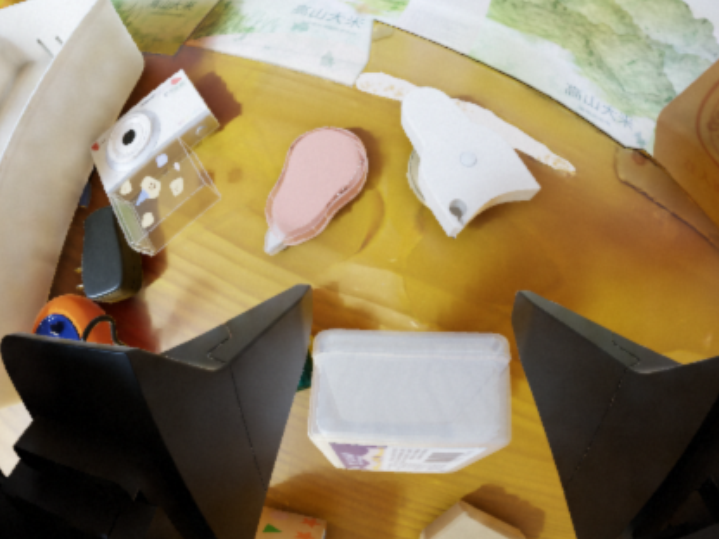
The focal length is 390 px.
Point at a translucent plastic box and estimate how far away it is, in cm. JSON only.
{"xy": [358, 425], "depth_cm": 9.9}
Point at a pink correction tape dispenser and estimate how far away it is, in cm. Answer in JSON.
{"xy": [301, 185], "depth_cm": 21.3}
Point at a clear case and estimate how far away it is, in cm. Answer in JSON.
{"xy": [154, 187], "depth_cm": 20.0}
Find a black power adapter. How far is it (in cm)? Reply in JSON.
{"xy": [109, 256], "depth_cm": 19.9}
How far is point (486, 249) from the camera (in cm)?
22.7
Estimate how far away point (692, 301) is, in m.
0.225
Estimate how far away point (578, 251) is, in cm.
22.8
